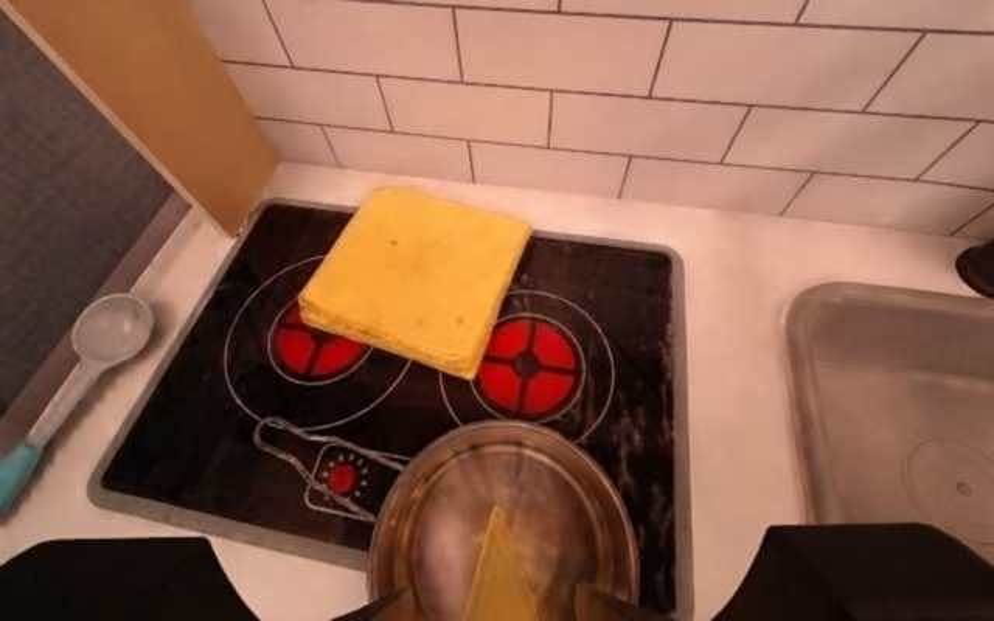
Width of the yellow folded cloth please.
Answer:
11 cm.
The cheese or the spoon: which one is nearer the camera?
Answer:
The cheese.
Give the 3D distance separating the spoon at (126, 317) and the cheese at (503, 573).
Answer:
25 cm.
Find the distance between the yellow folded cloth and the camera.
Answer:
24 cm.
